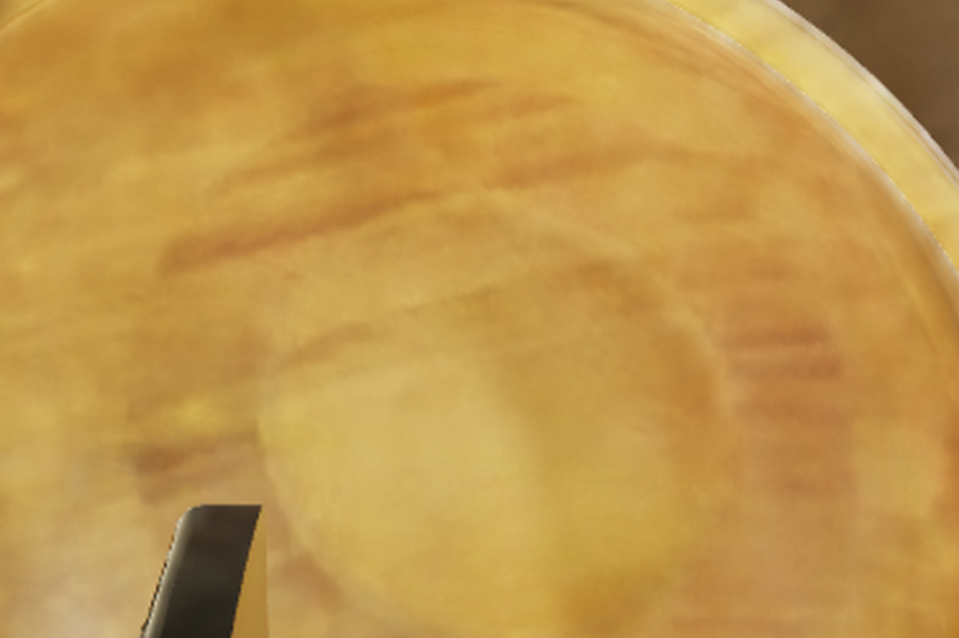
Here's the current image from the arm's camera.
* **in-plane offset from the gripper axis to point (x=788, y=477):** 5.7 centimeters right, 9.7 centimeters down
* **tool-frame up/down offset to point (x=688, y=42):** 1.2 centimeters up
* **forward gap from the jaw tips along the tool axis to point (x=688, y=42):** 20.1 centimeters
